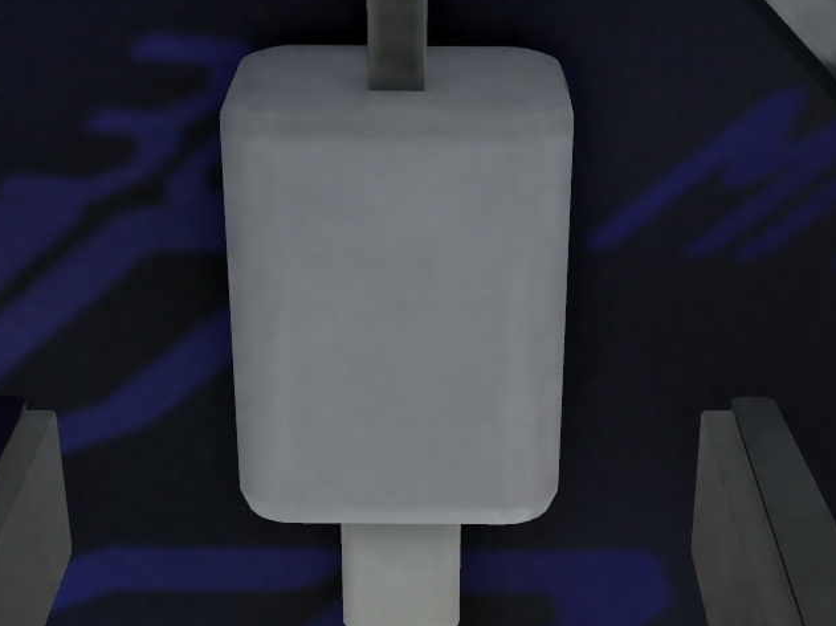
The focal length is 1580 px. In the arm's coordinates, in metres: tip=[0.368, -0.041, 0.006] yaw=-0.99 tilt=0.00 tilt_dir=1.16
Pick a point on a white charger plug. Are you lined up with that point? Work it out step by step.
White charger plug: at (366, 209)
Going straight down, the gripper lands at: (388, 377)
Error right in the picture ≈ -0.002 m
Error up in the picture ≈ 0.021 m
Picture right, in the arm's axes = (cos(yaw), sin(yaw)) = (cos(-0.99), sin(-0.99)) = (0.549, -0.836)
Picture up, in the arm's axes = (-sin(yaw), cos(yaw)) = (0.836, 0.549)
Move = error right × picture right + error up × picture up = -0.002 × (0.549, -0.836) + 0.021 × (0.836, 0.549) = (0.016, 0.013) m
Target = tip + move = (0.368, -0.041) + (0.016, 0.013) = (0.384, -0.028) m
Distance to move = √(0.016² + 0.013²) = 0.021 m
Lined up (within 0.02 m)? 0.021 ≥ 0.02, so no
